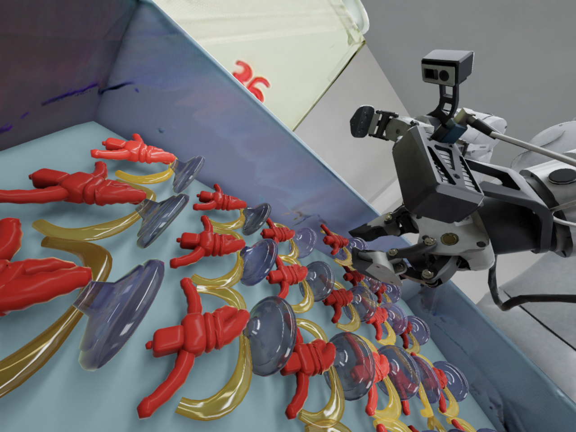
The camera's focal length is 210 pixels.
[request] How far away from the viewer does point x=128, y=129 sit?
A. 35.9 centimetres
B. 8.4 centimetres
C. 17.3 centimetres
[reply] C.
[request] Does the camera see point x=65, y=279 from a shorter distance than point x=388, y=263?
A. Yes
B. No
[reply] A.
[request] From this vantage point, how far off is point x=562, y=150?
A. 45.9 centimetres
B. 71.6 centimetres
[reply] A.
[request] How far into the scene is point x=69, y=95, counting from the camera?
A. 6.2 centimetres
B. 12.6 centimetres
C. 52.2 centimetres
D. 25.6 centimetres
[reply] B.
[request] Could you tell me how far apart point x=446, y=221 and point x=65, y=279 really are?
A. 18.1 centimetres
B. 12.2 centimetres
[reply] A.
